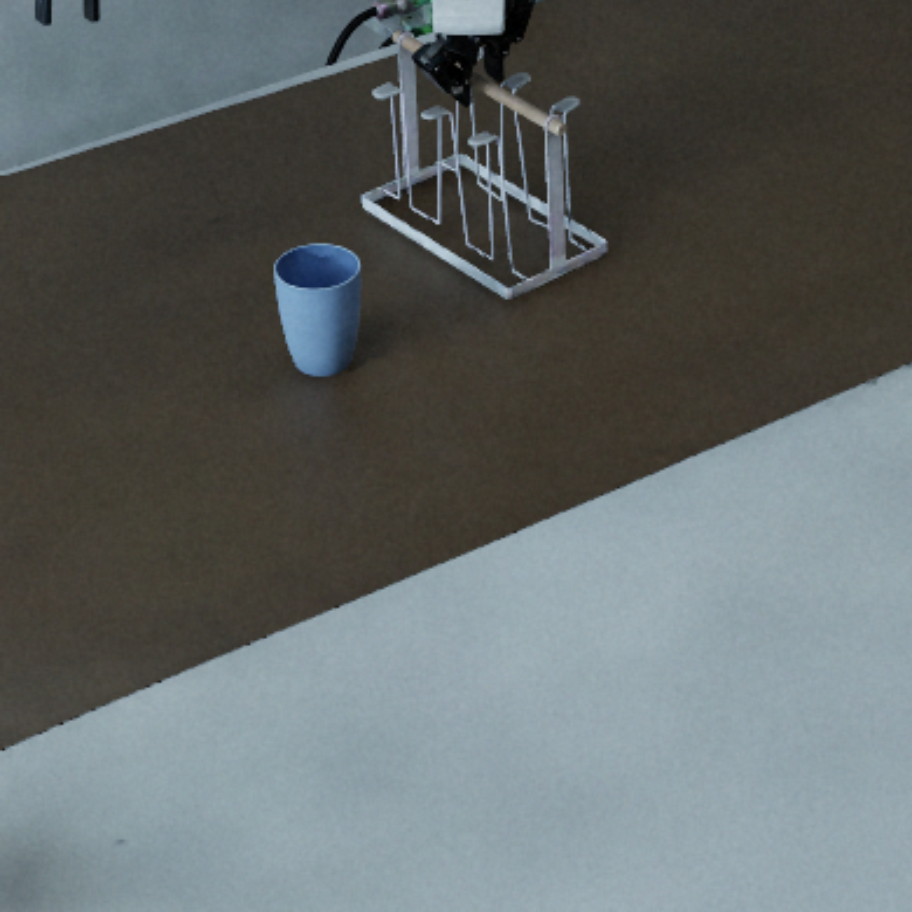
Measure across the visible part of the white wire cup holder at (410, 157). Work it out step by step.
Real size: about 20.2 cm
Edge pixels: (455, 268), (524, 73)
Size in the image = sqrt((524 - 455)^2 + (268 - 73)^2) = 207 px
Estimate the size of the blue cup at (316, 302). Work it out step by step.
Real size: about 12.3 cm
Edge pixels: (316, 243), (316, 376)
Size in the image = 376 - 243 = 133 px
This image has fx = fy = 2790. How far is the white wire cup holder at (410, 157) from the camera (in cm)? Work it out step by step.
Distance from the camera = focal length * real size / size in the image = 2790 * 20.2 / 207 = 272.3 cm
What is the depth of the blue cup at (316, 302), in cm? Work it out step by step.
Distance from the camera = focal length * real size / size in the image = 2790 * 12.3 / 133 = 258.0 cm
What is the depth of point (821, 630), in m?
2.303
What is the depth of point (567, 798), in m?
2.130
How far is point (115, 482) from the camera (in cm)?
243.7
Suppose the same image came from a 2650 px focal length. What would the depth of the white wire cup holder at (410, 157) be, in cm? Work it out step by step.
Distance from the camera = focal length * real size / size in the image = 2650 * 20.2 / 207 = 258.6 cm
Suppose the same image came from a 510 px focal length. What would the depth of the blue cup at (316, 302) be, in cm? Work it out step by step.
Distance from the camera = focal length * real size / size in the image = 510 * 12.3 / 133 = 47.2 cm
